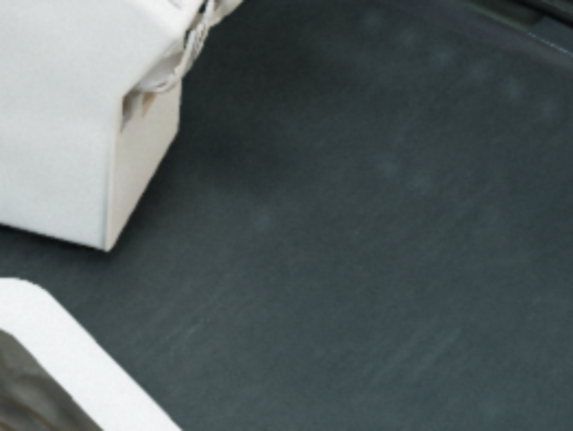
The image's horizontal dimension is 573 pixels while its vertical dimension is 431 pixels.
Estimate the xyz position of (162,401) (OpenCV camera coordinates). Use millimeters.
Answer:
(-39, 59, 851)

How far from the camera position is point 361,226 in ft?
3.031

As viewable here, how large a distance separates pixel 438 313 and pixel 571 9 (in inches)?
7.08

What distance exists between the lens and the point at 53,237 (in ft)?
2.975

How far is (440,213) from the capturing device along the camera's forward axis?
0.932m

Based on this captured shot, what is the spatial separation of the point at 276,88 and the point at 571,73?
0.114 metres

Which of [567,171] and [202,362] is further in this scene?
[567,171]

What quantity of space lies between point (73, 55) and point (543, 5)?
0.811 feet

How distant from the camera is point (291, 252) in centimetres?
91.0

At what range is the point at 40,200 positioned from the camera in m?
0.888

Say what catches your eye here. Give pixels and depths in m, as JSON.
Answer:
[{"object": "white angular box", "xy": [5, 123], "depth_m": 0.872}]

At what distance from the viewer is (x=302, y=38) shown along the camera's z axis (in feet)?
3.292

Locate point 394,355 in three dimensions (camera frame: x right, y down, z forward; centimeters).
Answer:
(3.6, 4.6, 87.6)

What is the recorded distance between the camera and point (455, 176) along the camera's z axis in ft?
3.112

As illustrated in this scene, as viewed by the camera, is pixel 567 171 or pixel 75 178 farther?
pixel 567 171

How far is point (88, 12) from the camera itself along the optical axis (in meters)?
0.834

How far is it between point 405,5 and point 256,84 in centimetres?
8.0
